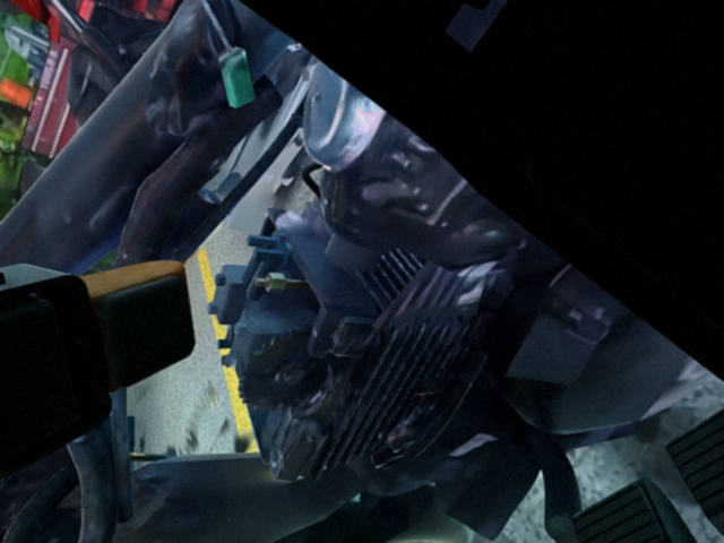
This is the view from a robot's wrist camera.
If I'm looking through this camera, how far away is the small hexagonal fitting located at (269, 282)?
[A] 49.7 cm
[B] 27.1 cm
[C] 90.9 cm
B
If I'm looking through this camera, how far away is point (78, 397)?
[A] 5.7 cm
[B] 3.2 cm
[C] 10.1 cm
C
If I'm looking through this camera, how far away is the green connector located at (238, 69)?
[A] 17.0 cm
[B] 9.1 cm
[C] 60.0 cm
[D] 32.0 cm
A
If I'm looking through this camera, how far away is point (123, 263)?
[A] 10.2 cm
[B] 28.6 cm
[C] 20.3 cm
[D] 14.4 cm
C
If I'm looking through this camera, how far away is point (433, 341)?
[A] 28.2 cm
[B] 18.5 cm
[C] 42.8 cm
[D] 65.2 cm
A
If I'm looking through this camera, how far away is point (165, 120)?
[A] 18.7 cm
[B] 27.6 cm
A
